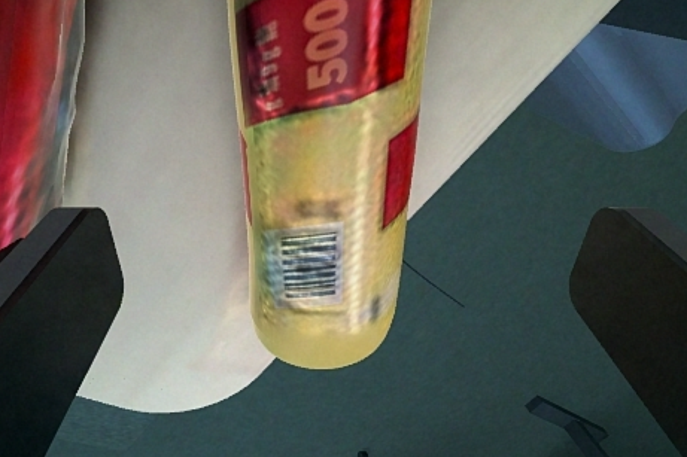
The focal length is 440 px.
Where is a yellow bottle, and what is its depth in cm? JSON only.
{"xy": [344, 14], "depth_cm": 10.4}
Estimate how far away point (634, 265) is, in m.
0.068
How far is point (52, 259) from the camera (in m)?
0.061
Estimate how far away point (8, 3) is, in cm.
8.5
